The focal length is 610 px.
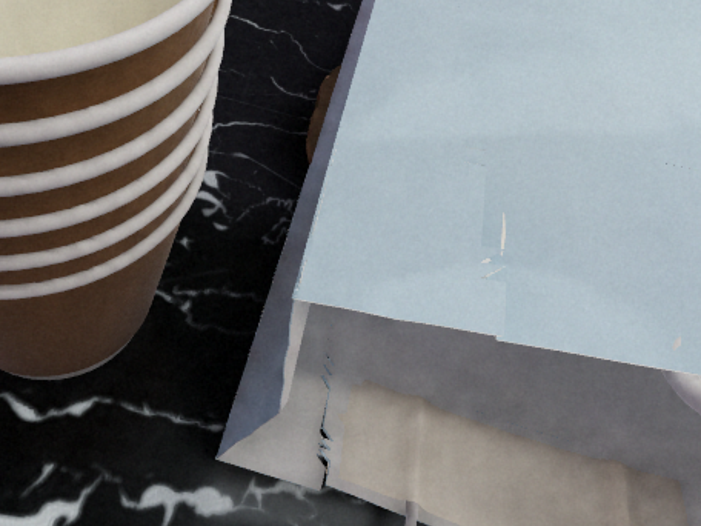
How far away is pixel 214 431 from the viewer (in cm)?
20.8

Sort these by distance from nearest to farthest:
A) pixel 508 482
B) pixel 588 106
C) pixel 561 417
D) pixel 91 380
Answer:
pixel 588 106 < pixel 91 380 < pixel 508 482 < pixel 561 417

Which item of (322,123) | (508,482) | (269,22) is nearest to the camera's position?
(508,482)

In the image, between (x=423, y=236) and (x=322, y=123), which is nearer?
(x=423, y=236)

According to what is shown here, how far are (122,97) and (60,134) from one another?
1.1 cm

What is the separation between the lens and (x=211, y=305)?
230mm

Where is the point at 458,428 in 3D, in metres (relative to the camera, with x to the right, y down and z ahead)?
(0.039, 0.060, 0.230)

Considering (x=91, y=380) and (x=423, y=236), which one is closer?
(x=423, y=236)

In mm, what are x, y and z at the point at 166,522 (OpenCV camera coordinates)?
(-57, 80, 191)

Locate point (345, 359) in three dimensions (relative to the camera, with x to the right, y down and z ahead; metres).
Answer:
(-0.002, 0.035, 0.225)

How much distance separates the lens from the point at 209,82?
113 millimetres

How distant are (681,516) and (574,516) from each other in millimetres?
42

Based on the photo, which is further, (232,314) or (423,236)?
(232,314)

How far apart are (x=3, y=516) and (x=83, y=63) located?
158 mm

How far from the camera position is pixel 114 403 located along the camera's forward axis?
203 mm

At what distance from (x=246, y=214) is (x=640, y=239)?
17.0 centimetres

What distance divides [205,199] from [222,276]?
37 mm

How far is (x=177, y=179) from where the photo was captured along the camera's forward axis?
0.128 meters

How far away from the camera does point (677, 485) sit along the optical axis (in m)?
0.242

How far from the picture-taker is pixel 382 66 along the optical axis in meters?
0.140

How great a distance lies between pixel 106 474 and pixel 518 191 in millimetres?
154

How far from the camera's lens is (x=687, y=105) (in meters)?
0.141

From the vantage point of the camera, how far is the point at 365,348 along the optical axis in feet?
0.758
